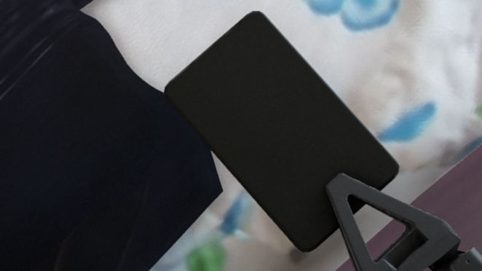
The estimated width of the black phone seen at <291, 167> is 4.8 in.
